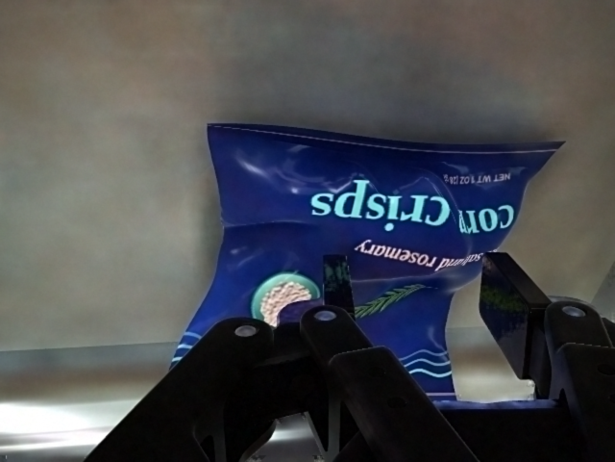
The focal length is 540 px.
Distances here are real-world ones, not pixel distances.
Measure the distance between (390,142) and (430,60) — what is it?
3.7 cm

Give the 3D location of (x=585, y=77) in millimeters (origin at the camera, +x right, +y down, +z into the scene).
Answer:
(101, -56, 196)

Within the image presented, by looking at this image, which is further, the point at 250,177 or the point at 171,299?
the point at 171,299

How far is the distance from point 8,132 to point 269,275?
103mm

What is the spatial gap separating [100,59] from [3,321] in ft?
0.446

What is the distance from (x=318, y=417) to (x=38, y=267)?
15.4 centimetres

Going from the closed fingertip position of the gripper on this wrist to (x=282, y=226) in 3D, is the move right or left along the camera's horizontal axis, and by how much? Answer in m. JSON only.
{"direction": "left", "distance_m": 0.042}

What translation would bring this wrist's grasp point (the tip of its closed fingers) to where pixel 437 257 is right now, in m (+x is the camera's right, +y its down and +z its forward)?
(0.012, -0.006, 0.013)

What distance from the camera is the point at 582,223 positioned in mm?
243

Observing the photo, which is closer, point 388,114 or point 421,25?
point 421,25

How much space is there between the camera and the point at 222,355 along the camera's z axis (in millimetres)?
108

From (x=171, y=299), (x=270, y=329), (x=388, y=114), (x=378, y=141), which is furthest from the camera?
(x=171, y=299)

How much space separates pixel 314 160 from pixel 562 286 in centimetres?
16.5

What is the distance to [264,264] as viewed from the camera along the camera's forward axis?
0.661 ft

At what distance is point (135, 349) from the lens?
0.262 meters

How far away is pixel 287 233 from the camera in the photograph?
19.5 centimetres

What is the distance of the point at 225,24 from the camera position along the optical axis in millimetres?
171

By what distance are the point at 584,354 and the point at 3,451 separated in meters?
0.266

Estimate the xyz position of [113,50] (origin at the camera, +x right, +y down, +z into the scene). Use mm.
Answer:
(-62, -57, 172)

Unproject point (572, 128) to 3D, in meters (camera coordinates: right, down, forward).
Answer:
(0.103, -0.040, 0.210)

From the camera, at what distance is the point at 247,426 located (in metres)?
0.120

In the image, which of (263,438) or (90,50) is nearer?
(263,438)

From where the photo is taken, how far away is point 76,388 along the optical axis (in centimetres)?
26.5

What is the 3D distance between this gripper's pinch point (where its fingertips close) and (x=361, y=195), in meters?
0.031

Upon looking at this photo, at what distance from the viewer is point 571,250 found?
253 millimetres

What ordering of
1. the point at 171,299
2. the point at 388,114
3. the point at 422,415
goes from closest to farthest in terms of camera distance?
1. the point at 422,415
2. the point at 388,114
3. the point at 171,299

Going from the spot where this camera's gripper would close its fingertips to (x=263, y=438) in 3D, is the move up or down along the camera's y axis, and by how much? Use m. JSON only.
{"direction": "down", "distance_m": 0.031}
